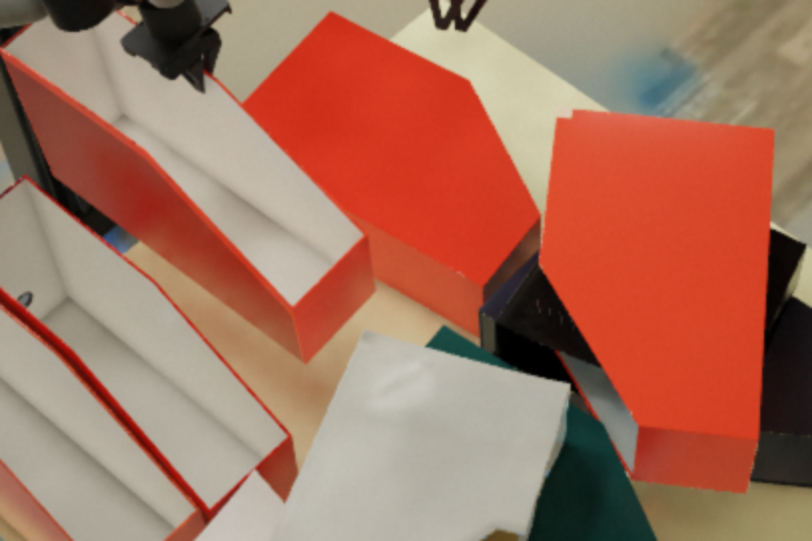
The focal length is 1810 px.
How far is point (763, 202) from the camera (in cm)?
195.8
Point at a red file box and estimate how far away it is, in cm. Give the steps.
Pixel: (278, 216)
Opposite edges: (13, 35), (366, 301)
Size in pixels = √((366 - 13)² + (301 - 35)²) = 442 px
True size ≈ 46.9 cm
Depth = focal length × true size / size in pixels = 1810 × 46.9 / 442 = 192.1 cm
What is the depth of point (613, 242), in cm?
193.0
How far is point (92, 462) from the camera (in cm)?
204.6
